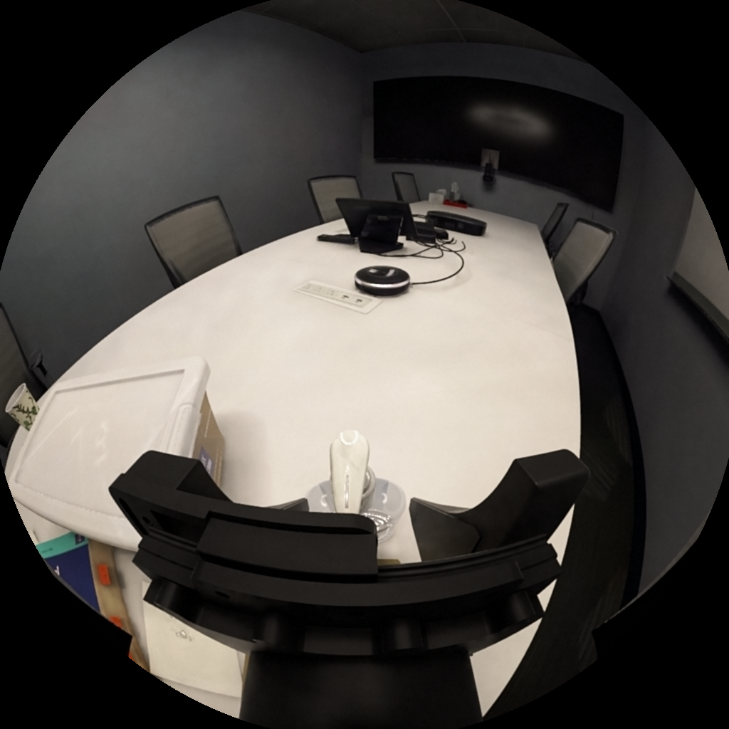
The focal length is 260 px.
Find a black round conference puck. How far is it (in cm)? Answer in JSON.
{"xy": [375, 283], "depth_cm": 56.2}
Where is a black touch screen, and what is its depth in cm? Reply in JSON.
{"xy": [391, 218], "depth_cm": 72.0}
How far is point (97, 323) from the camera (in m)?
0.99
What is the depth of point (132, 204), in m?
0.91
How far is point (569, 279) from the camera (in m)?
0.92
